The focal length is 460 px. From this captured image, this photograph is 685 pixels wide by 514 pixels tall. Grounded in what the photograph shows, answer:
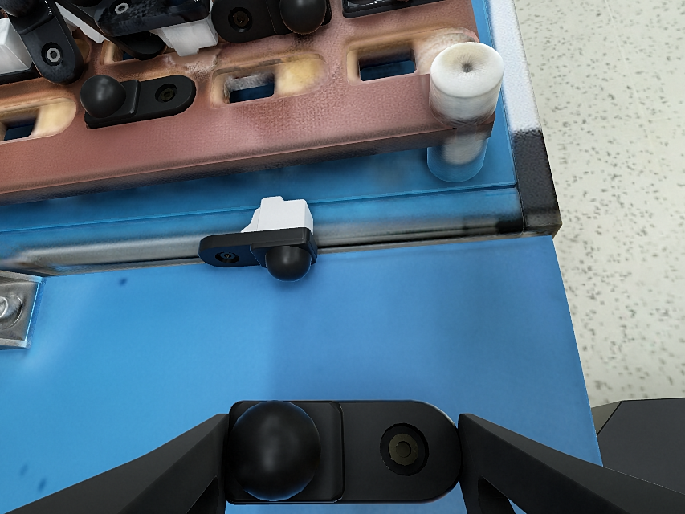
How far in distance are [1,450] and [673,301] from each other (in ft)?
3.98

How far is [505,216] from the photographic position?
208 mm

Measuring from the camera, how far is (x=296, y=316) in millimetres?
204

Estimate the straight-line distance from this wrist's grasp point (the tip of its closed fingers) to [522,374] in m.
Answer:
0.10

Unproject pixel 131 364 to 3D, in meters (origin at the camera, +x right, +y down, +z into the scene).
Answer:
(-0.097, 0.049, 0.206)

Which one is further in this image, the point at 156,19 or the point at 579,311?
the point at 579,311

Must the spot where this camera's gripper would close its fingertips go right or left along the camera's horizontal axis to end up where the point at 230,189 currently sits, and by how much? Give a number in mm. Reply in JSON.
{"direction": "left", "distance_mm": 58}

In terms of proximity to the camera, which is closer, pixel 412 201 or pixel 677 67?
pixel 412 201

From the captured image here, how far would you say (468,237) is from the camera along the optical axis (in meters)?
0.21

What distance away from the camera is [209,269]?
21.9cm

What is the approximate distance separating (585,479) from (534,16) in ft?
5.30

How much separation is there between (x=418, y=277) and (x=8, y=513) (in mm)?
169

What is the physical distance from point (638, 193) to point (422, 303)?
117.6 centimetres

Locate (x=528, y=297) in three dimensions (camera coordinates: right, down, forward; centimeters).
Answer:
(7.6, 1.7, 19.2)

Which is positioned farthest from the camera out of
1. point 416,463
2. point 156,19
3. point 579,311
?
point 579,311

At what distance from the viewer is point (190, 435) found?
3.30 inches

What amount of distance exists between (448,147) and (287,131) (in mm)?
67

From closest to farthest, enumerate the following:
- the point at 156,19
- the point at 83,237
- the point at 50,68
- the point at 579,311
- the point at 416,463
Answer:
the point at 416,463
the point at 156,19
the point at 50,68
the point at 83,237
the point at 579,311

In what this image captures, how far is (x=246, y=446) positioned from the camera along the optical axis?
3.62 inches

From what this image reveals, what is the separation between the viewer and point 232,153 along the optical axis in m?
0.19

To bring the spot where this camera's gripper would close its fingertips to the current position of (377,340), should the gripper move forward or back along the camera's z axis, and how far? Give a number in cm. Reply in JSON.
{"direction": "forward", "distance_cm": 8.6}

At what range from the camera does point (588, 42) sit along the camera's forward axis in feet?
4.37

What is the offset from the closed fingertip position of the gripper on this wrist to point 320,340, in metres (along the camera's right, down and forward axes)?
(-0.010, -0.007, 0.090)

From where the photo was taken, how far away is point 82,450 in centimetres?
19.5

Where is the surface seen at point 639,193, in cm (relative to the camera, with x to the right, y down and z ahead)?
(71.1, -15.1, 114.5)

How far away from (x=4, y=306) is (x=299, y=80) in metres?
0.18

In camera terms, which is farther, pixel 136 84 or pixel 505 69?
pixel 505 69
